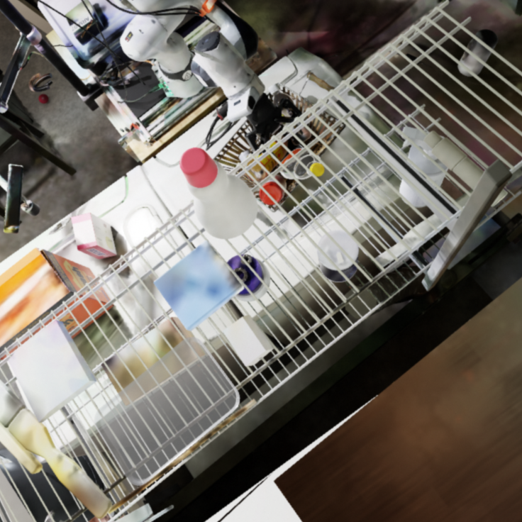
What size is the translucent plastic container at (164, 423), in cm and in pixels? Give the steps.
Real size ≈ 21.6 cm
Opposite edges: (112, 454), (219, 366)
Size in pixels = √((219 − 112)² + (454 − 366)²) = 139 px
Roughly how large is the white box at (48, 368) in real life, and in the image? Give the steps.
Real size ≈ 12.4 cm
Opposite edges: (31, 338), (68, 402)
Size in pixels = √((68 − 31)² + (402 − 338)²) = 74 px
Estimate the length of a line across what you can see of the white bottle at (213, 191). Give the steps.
Real size ≈ 8.2 cm
Opposite edges: (193, 205), (237, 176)
Size in pixels = √((237 − 193)² + (205 − 176)²) = 53 px
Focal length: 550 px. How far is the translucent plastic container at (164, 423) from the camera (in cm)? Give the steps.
Distance = focal length × real size / size in pixels = 550 × 21.6 / 139 = 85.5 cm
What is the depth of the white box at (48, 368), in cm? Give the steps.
Distance = focal length × real size / size in pixels = 550 × 12.4 / 74 = 92.2 cm
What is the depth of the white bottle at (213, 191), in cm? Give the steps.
Distance = focal length × real size / size in pixels = 550 × 8.2 / 53 = 85.1 cm
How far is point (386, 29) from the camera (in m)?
2.748
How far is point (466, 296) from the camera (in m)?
2.317
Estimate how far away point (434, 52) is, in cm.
265.5
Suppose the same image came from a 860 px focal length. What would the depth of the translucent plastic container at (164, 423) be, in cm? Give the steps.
Distance = focal length × real size / size in pixels = 860 × 21.6 / 139 = 133.6 cm
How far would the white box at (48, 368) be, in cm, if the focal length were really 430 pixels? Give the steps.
Distance = focal length × real size / size in pixels = 430 × 12.4 / 74 = 72.1 cm
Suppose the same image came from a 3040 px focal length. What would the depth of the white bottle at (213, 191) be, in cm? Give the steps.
Distance = focal length × real size / size in pixels = 3040 × 8.2 / 53 = 470.3 cm
